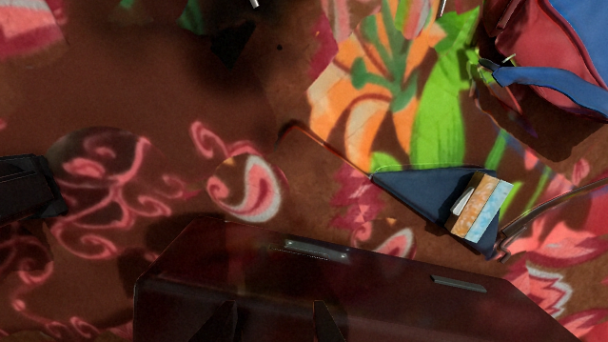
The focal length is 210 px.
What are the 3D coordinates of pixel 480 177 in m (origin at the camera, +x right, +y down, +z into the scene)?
(0.164, 0.006, 0.198)

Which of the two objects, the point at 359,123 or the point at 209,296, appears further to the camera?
the point at 359,123

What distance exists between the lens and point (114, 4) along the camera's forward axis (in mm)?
174

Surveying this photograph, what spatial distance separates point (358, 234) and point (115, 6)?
0.308m

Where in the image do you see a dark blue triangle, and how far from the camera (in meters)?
(446, 183), 0.218 meters

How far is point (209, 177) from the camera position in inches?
8.57

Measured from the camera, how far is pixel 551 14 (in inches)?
6.68

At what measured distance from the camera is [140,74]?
0.189m

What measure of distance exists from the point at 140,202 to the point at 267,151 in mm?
147

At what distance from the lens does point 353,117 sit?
0.204 meters

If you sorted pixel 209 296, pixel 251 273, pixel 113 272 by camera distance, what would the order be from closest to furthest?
1. pixel 209 296
2. pixel 251 273
3. pixel 113 272

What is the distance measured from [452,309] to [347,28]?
0.857ft

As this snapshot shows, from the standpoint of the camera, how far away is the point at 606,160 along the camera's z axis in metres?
0.222

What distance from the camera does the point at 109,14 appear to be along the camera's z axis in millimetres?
176

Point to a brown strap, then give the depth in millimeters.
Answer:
[508,230], 239 millimeters

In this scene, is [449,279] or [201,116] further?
[449,279]

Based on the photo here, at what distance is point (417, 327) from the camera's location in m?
0.161

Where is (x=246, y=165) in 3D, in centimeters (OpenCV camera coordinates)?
(-5.8, -0.6, 21.5)

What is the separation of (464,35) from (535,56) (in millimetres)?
60
